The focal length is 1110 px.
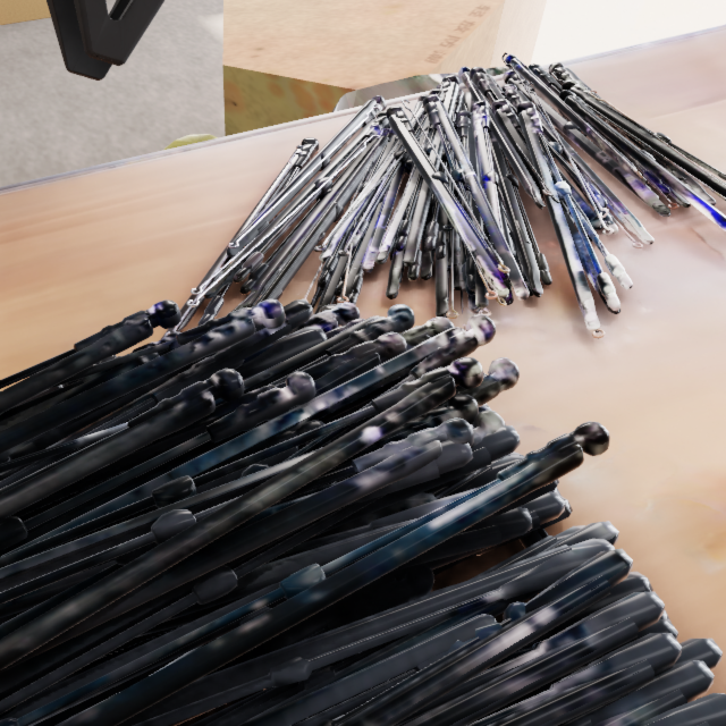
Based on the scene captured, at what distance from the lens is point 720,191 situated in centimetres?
48.6

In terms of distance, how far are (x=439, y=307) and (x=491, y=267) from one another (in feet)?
0.08

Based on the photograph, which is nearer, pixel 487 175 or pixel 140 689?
pixel 140 689

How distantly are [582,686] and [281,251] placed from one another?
0.844ft

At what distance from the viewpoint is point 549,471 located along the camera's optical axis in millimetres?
279

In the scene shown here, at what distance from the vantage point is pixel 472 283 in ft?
1.39

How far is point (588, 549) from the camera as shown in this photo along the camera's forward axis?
28.4 cm

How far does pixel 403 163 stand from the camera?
52.6 cm

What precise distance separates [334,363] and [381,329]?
28 millimetres

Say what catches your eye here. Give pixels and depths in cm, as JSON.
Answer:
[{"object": "long thin dark rod", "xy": [514, 486], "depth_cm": 27.6}, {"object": "long thin shiny rod", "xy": [500, 137], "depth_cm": 53.7}, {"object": "long thin black rod", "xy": [65, 615], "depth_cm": 24.1}]

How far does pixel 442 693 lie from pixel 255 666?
0.144 ft

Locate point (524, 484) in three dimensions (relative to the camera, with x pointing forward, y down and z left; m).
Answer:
(0.277, 0.030, -0.040)

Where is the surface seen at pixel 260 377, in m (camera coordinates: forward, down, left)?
(0.324, 0.004, 0.030)

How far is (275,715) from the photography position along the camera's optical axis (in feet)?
0.81

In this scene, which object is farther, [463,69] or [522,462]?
[463,69]

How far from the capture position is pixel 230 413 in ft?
0.97

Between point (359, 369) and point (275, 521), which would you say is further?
point (359, 369)

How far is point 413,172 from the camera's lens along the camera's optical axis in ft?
1.68
